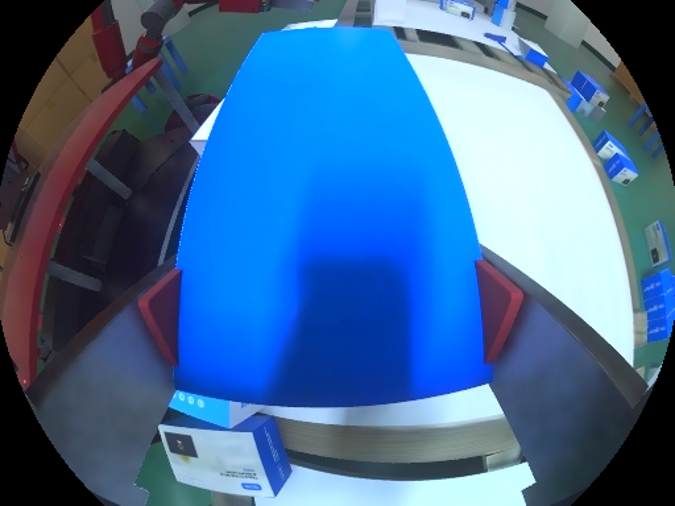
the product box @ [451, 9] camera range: 746 millimeters
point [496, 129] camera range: 392 millimeters
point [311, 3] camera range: 235 millimeters
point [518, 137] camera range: 383 millimeters
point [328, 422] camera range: 251 millimeters
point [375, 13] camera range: 734 millimeters
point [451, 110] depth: 418 millimeters
